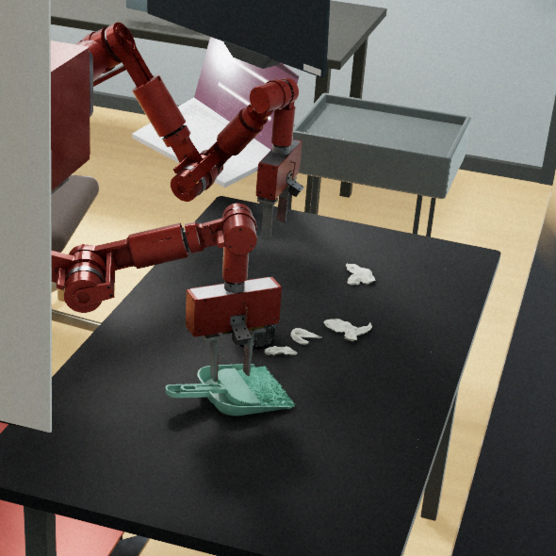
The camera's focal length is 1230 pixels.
How far is it from the green hand brush @ 251,389 over to the green dustpan @ 227,404? It comes to 0.09 m.
How far off is the green dustpan @ 227,404 from whoever took this picture? Its depth is about 2.15 m.
Depth-wise, which is further back, pixel 237,319 or pixel 109,52? Probably pixel 109,52.
What's the depth to the green hand brush @ 251,389? The depth is 2.23 m.
Quick one: depth of pixel 234,271? I'd say 2.12 m.
distance from camera to pixel 57,158? I'd estimate 2.27 m.
